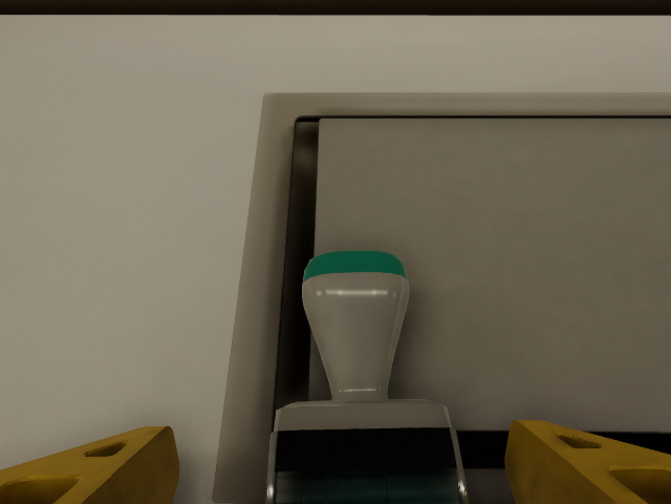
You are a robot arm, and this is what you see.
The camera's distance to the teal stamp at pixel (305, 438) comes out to 8 centimetres.
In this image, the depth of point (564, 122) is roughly 15 centimetres.
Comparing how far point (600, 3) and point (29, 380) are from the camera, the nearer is point (29, 380).
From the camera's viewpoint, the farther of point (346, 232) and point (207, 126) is point (207, 126).
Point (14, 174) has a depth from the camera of 15 centimetres.
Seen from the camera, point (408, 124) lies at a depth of 15 centimetres.
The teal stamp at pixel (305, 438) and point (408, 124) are 11 centimetres apart.
